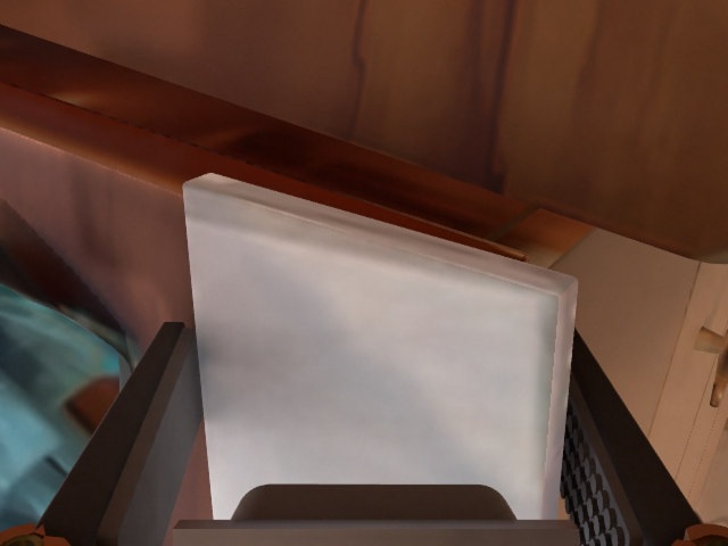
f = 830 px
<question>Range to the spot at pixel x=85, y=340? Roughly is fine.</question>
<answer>0.19 m.</answer>
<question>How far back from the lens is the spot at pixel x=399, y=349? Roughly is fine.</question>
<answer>0.14 m.</answer>
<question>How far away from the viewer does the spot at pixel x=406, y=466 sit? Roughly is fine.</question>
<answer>0.15 m.</answer>
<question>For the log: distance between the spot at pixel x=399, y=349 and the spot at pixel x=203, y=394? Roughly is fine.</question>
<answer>0.05 m.</answer>
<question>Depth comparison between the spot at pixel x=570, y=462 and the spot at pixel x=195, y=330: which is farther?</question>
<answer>The spot at pixel x=195, y=330.</answer>
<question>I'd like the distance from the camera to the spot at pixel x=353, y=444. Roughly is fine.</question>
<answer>0.15 m.</answer>
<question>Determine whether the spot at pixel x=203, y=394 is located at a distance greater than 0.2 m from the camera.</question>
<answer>No.</answer>
